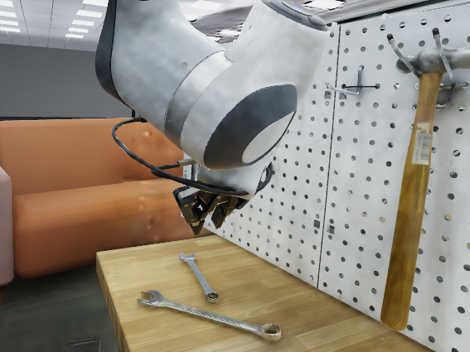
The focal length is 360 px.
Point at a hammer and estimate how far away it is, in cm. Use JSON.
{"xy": [428, 92], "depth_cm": 39.1}
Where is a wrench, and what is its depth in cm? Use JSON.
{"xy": [206, 289], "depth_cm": 54.1}
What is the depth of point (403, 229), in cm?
39.5
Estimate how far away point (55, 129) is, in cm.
218.5
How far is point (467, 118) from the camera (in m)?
0.397
